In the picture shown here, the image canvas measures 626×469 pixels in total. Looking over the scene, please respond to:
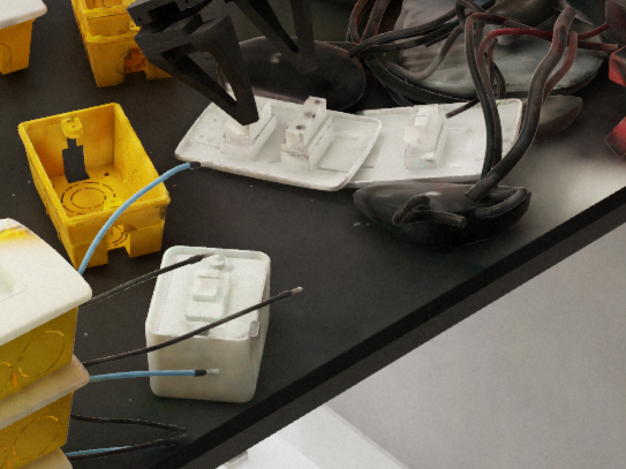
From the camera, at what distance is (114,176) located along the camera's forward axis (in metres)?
1.522

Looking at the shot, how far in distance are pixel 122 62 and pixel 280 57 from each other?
10.8cm

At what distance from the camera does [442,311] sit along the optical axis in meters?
1.444

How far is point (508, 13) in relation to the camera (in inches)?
62.79

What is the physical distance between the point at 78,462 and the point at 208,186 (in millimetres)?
264

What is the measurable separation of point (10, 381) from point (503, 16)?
1.641 feet

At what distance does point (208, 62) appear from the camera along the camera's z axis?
1.632m

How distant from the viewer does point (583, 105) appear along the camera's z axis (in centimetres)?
159.2

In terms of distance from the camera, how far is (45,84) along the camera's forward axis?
1.611 m

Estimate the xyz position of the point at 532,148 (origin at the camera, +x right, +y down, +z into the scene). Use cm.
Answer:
(14.4, -5.7, 155.4)

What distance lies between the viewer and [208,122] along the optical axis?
5.138 ft

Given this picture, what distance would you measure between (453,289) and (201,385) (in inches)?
7.22

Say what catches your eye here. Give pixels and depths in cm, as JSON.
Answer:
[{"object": "white switch plate", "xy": [294, 135], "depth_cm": 150.8}]

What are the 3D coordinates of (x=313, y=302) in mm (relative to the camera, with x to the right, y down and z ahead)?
(0, 41, 1429)

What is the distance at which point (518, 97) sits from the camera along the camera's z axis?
1.578m

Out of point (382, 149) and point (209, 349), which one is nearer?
point (209, 349)

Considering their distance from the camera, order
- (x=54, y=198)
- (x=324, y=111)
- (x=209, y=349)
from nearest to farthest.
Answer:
(x=209, y=349) < (x=54, y=198) < (x=324, y=111)
